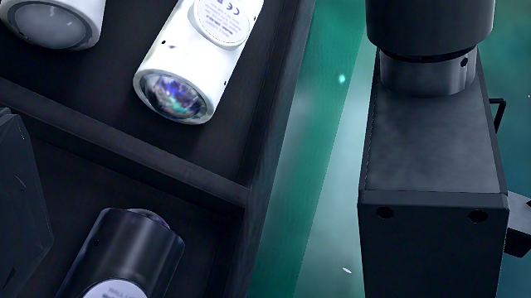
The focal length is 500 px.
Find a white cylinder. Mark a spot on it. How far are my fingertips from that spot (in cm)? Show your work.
Where the fingertips would meet: pixel (295, 170), depth ≈ 8.0 cm
White cylinder: pixel (198, 61), depth ≈ 29.1 cm
Ahead = object depth - fingertip depth = 29.1 - 8.0 = 21.1 cm
Right of the fingertips ≈ -4.4 cm
Down from the fingertips ≈ -5.5 cm
Distance = √(ahead² + right² + down²) = √(21.1² + (-4.4)² + (-5.5)²) = 22.2 cm
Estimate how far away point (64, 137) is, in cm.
27.2
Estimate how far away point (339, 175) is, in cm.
40.6
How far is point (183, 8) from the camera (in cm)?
31.2
